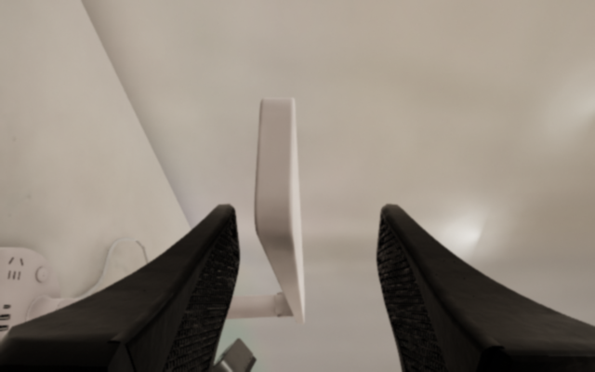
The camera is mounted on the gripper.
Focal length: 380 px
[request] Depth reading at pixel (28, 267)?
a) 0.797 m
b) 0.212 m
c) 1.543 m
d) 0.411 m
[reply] d
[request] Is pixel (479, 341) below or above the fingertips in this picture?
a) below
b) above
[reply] a
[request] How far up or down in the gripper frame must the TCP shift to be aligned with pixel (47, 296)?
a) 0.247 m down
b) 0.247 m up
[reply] a
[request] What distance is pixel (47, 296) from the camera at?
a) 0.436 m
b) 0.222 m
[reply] a
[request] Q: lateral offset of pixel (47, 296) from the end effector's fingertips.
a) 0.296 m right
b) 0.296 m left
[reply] b
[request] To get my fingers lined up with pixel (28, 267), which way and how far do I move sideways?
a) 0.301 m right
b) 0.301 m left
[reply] b
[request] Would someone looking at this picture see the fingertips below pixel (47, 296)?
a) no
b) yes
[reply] a
